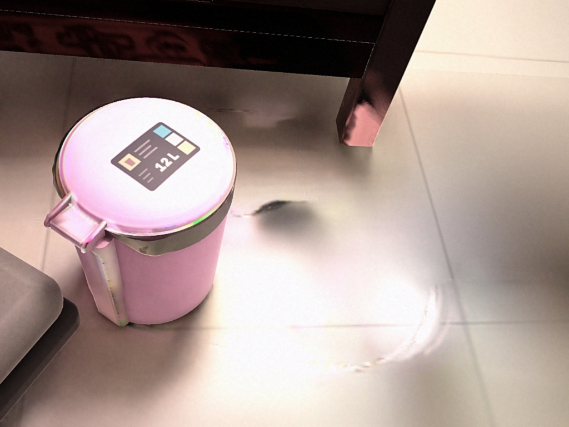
Of the spot at column 91, row 30 and the pink pedal bin at pixel column 125, row 224, which sits deeper in the scene?
=> spot at column 91, row 30
Tell me if the spot at column 439, row 244 is beyond 50 cm from the camera. Reply YES or NO.
=> YES
Does the gap between the lens and the spot at column 437, row 296 exceed 200 cm? Reply YES or NO.
=> NO
Depth of the spot at column 389, row 139 from the viewer in centimetres? Just the number.
=> 140.3
i need the depth for the spot at column 4, row 408
Answer in centimetres. Just the number.
=> 84.4
